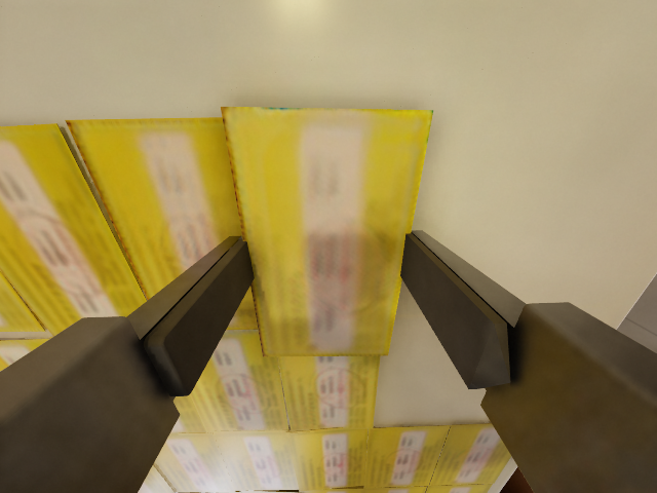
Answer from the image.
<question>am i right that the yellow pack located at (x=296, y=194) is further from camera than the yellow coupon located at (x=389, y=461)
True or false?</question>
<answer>false</answer>
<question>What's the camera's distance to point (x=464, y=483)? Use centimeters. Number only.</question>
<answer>17.8</answer>
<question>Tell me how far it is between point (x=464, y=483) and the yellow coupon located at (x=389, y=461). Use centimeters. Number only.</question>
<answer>7.9</answer>
